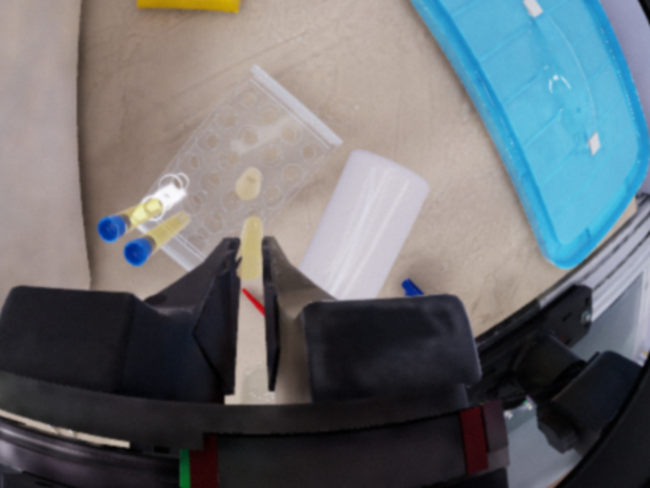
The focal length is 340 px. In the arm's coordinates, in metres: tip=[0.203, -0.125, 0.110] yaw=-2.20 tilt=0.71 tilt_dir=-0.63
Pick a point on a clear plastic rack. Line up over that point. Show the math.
Clear plastic rack: at (252, 154)
Going straight down, the gripper lands at: (254, 204)
Offset right in the picture ≈ 0.000 m
Offset up in the picture ≈ 0.031 m
Picture right, in the arm's axes = (cos(yaw), sin(yaw)) = (cos(-2.20), sin(-2.20)) = (-0.589, -0.808)
Picture up, in the arm's axes = (-sin(yaw), cos(yaw)) = (0.808, -0.589)
Move = offset right × picture right + offset up × picture up = 0.000 × (-0.589, -0.808) + 0.031 × (0.808, -0.589) = (0.025, -0.018) m
New position = tip + move = (0.203, -0.125) + (0.025, -0.018) = (0.228, -0.143) m
Distance to move = √(0.025² + (-0.018)²) = 0.031 m
Already lined up (within 0.02 m)? 0.031 ≥ 0.02, so no
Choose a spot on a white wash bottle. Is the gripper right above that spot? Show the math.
White wash bottle: at (354, 213)
Going straight down, the gripper lands at: (254, 204)
Offset right in the picture ≈ 0.059 m
Offset up in the picture ≈ -0.003 m
Picture right, in the arm's axes = (cos(yaw), sin(yaw)) = (cos(-2.20), sin(-2.20)) = (-0.589, -0.808)
Picture up, in the arm's axes = (-sin(yaw), cos(yaw)) = (0.808, -0.589)
Move = offset right × picture right + offset up × picture up = 0.059 × (-0.589, -0.808) + (-0.003) × (0.808, -0.589) = (-0.037, -0.046) m
New position = tip + move = (0.203, -0.125) + (-0.037, -0.046) = (0.166, -0.171) m
Distance to move = √((-0.037)² + (-0.046)²) = 0.059 m
Lined up (within 0.02 m)? 0.059 ≥ 0.02, so no
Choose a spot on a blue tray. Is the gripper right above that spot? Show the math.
Blue tray: at (518, 33)
Going straight down, the gripper lands at: (254, 204)
Offset right in the picture ≈ 0.223 m
Offset up in the picture ≈ 0.146 m
Picture right, in the arm's axes = (cos(yaw), sin(yaw)) = (cos(-2.20), sin(-2.20)) = (-0.589, -0.808)
Picture up, in the arm's axes = (-sin(yaw), cos(yaw)) = (0.808, -0.589)
Move = offset right × picture right + offset up × picture up = 0.223 × (-0.589, -0.808) + 0.146 × (0.808, -0.589) = (-0.013, -0.266) m
New position = tip + move = (0.203, -0.125) + (-0.013, -0.266) = (0.190, -0.391) m
Distance to move = √((-0.013)² + (-0.266)²) = 0.266 m
Lined up (within 0.02 m)? 0.266 ≥ 0.02, so no
